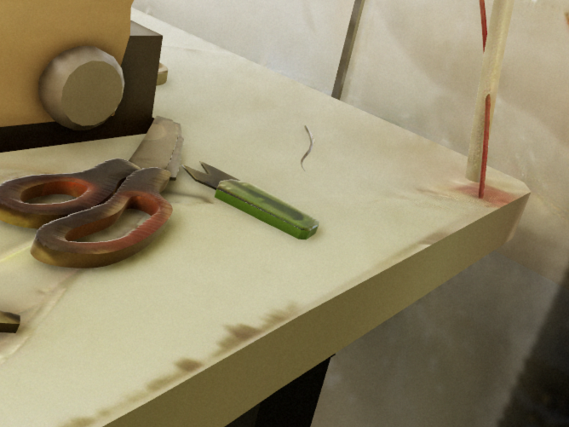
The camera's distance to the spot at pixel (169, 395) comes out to 274 millimetres.
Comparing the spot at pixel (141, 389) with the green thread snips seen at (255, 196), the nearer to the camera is the spot at pixel (141, 389).
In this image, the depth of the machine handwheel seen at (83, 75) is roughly 453 millimetres.
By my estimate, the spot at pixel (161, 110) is 564 millimetres from the camera.
